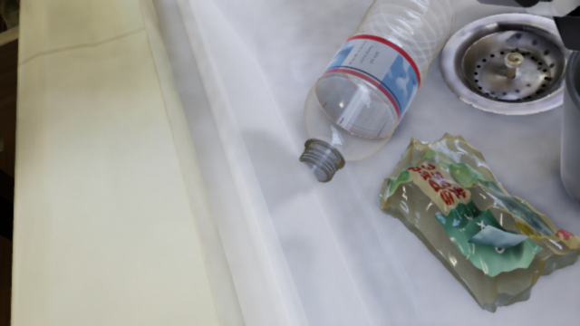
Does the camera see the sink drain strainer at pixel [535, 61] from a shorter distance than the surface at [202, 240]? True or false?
False.
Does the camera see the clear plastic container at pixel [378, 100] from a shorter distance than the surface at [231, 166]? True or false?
False.
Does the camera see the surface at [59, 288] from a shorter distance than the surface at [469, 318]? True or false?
True.
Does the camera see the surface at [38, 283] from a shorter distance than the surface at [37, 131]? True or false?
True.
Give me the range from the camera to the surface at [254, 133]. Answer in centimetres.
23 centimeters.
